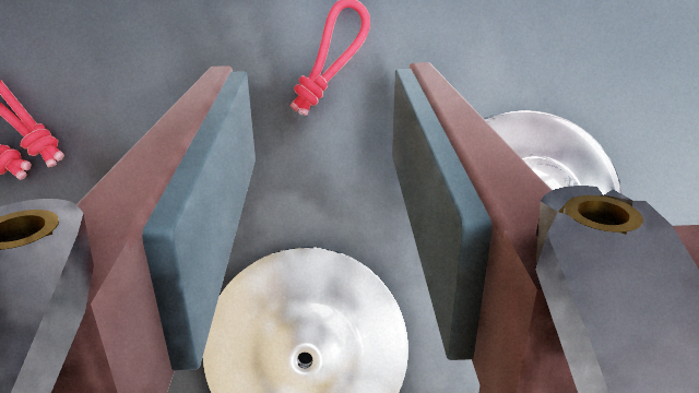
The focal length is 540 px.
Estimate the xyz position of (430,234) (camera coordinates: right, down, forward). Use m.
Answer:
(0.011, 0.005, 0.072)

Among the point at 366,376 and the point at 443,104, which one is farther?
the point at 366,376

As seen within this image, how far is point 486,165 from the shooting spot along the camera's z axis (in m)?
0.064

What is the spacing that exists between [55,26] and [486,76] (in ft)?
0.379

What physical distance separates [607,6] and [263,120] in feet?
0.325

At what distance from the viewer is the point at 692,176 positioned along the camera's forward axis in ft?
0.483

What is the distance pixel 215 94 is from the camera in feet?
0.296

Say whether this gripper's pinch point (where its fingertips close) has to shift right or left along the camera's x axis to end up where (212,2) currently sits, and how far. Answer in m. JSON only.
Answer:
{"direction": "left", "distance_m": 0.031}

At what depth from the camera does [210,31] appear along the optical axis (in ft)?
0.467

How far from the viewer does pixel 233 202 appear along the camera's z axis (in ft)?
0.284

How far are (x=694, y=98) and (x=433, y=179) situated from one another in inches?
4.62

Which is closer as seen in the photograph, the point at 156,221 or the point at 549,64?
the point at 156,221

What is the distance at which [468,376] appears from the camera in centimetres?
14.5

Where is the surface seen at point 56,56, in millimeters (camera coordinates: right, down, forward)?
(-77, -37, 141)

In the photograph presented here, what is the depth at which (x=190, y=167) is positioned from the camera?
0.217 feet

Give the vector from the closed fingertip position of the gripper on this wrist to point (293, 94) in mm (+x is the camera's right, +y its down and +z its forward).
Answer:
(-10, -11, 34)

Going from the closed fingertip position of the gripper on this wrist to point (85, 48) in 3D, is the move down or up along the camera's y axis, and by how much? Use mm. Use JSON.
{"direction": "up", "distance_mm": 23}

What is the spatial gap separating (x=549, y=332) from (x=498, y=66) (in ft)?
0.374

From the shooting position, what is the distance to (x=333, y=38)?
0.144m

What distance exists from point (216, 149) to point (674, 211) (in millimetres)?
130

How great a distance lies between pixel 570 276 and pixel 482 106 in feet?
0.375

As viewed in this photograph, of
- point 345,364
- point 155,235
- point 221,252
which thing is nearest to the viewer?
point 155,235

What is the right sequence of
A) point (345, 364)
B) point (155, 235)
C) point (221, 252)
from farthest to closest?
point (345, 364), point (221, 252), point (155, 235)

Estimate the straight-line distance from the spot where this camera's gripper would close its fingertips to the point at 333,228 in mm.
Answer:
42

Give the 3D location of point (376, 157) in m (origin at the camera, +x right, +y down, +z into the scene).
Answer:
(0.007, -0.010, 0.144)

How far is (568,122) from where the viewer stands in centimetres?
14.3

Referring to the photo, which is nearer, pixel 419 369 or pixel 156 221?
pixel 156 221
